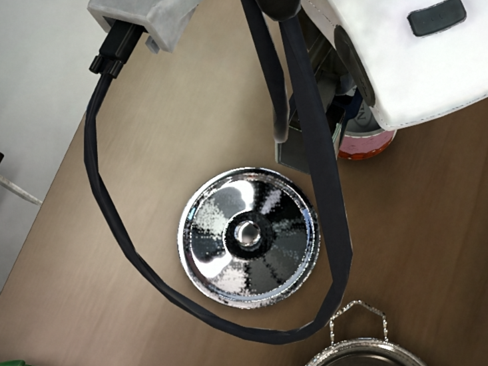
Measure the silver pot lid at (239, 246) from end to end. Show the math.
Actual size ≈ 9.8 cm
Opposite edges: (197, 289), (299, 187)
Size in the image = √((299 - 197)² + (289 - 187)²) = 144 px
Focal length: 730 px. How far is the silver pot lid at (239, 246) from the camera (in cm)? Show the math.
Distance = focal length × actual size / size in the image = 730 × 9.8 / 144 = 49.7 cm
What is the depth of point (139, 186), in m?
0.516
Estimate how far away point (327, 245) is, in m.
0.236
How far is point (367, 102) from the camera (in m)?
0.285
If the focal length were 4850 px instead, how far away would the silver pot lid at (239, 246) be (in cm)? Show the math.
Distance = focal length × actual size / size in the image = 4850 × 9.8 / 144 = 330.1 cm
